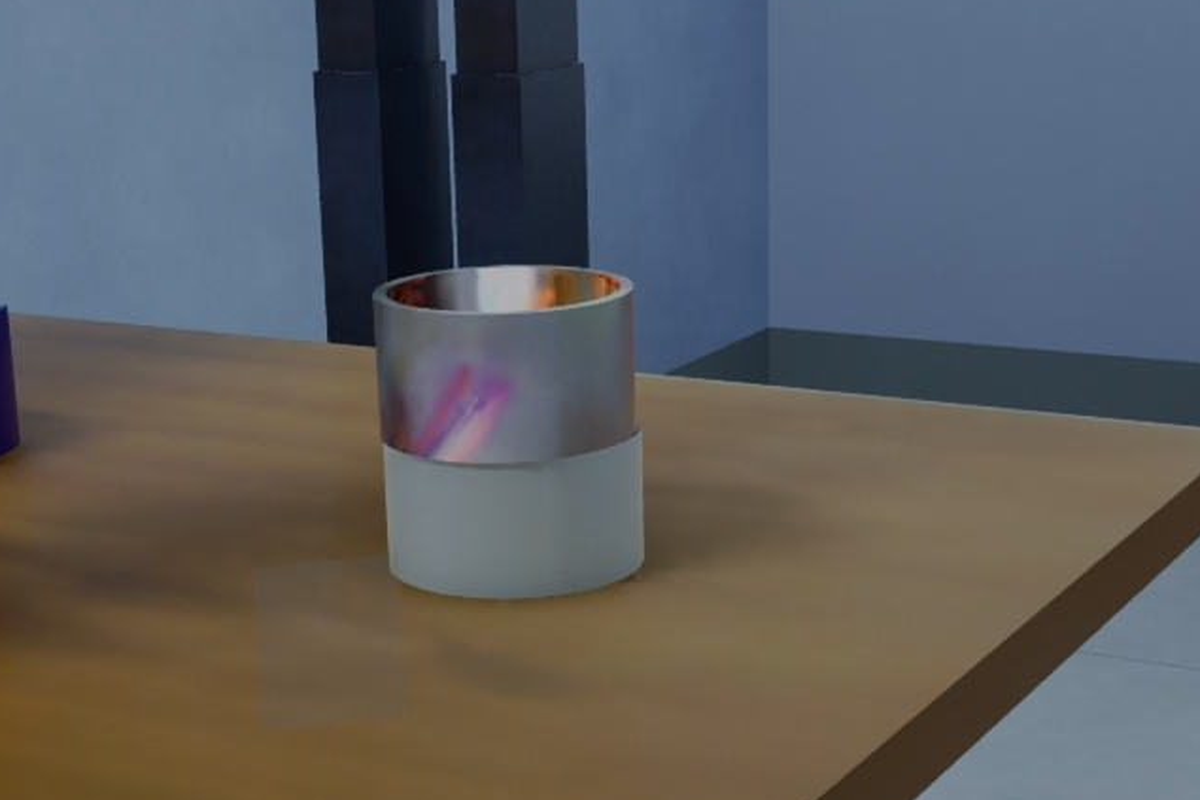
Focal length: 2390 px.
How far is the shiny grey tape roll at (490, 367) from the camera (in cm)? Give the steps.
Real size ≈ 8.2 cm
Edges: (376, 370), (634, 357)
Size in pixels = √((634 − 376)² + (370 − 357)²) = 258 px
Distance = focal length × real size / size in pixels = 2390 × 8.2 / 258 = 76.0 cm
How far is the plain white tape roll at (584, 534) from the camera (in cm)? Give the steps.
Real size ≈ 8.3 cm
Edges: (387, 529), (642, 502)
Size in pixels = √((642 − 387)² + (529 − 502)²) = 256 px
Distance = focal length × real size / size in pixels = 2390 × 8.3 / 256 = 77.5 cm
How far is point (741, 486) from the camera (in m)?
0.876
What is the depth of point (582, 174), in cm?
139.7
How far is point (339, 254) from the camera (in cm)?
141.4
